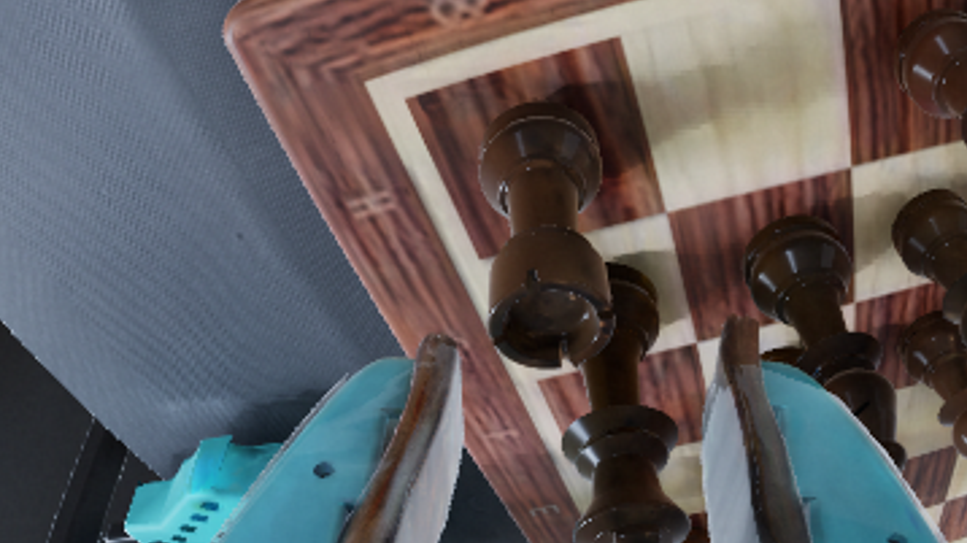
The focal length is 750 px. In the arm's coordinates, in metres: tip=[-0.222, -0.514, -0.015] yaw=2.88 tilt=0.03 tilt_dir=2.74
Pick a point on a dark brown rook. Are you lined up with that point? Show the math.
Dark brown rook: pixel (563, 276)
Spot straight below the gripper: (591, 178)
Offset right in the image ≈ -0.006 m
Offset up in the image ≈ 0.006 m, after correcting for the viewing angle (in raw pixels, the point is below the landing spot)
Image right, in the arm's axes = (cos(yaw), sin(yaw)) = (cos(2.88), sin(2.88)) = (-0.966, 0.259)
Image up, in the arm's axes = (-sin(yaw), cos(yaw)) = (-0.259, -0.966)
Move = offset right · image right + offset up · image up = -0.006 · (-0.966, 0.259) + 0.006 · (-0.259, -0.966) = (0.004, -0.007) m
New position = tip + move = (-0.222, -0.514) + (0.004, -0.007) = (-0.218, -0.521) m
Distance to move = √(0.004² + (-0.007)²) = 0.008 m
Lined up (within 0.02 m)? 0.008 < 0.02, so yes
